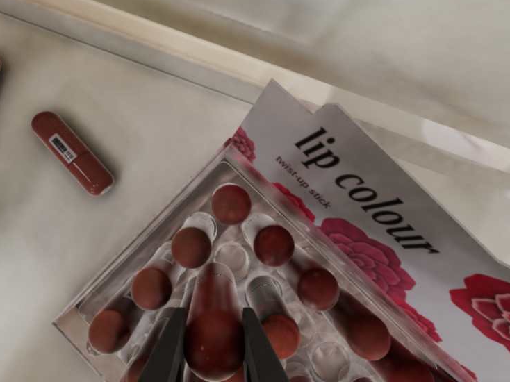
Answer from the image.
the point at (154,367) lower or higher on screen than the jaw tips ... lower
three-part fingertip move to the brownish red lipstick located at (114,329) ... 5.0 cm to the left, 4.1 cm down and 2.4 cm forward
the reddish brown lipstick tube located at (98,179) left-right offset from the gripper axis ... 8.5 cm to the left
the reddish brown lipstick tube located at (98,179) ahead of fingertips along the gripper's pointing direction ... 11.5 cm
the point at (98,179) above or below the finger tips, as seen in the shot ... above
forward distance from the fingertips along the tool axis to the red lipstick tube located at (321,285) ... 3.3 cm
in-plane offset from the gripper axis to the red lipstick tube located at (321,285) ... 5.3 cm to the right and 2.1 cm down
